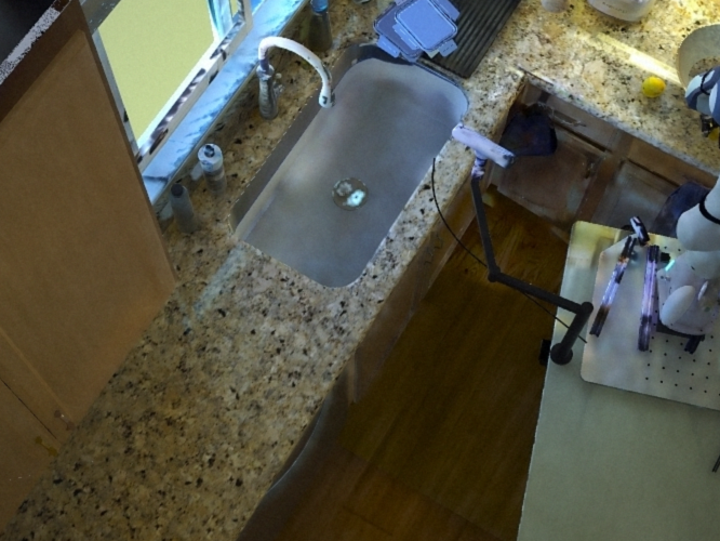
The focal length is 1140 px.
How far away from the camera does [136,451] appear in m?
2.908

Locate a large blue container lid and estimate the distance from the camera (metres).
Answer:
(389, 38), 3.378 metres

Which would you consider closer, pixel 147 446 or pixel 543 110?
pixel 147 446

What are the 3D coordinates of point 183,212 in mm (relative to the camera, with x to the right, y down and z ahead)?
(-468, -153, 3028)

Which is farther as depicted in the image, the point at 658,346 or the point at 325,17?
the point at 325,17

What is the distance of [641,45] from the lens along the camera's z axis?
3.406m

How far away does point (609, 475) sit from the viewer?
2.891 meters

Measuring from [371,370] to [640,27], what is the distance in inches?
53.91

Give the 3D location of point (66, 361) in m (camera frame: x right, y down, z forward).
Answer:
(-0.574, 0.179, 2.236)

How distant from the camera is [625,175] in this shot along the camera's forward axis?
355.7 cm

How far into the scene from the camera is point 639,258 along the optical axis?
122.65 inches

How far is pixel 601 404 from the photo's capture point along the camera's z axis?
9.726 feet

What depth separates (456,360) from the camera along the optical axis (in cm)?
397.2

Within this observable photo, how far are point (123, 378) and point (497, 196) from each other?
5.800 ft

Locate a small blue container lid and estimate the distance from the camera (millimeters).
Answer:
(426, 20), 3389 millimeters

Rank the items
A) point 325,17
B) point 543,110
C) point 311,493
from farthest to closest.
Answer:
point 311,493 → point 543,110 → point 325,17

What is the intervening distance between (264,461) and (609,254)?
3.579 ft

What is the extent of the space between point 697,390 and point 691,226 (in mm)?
510

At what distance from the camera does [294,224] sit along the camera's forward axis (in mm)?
3425

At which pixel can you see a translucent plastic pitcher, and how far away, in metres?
[554, 2], 3.411 metres
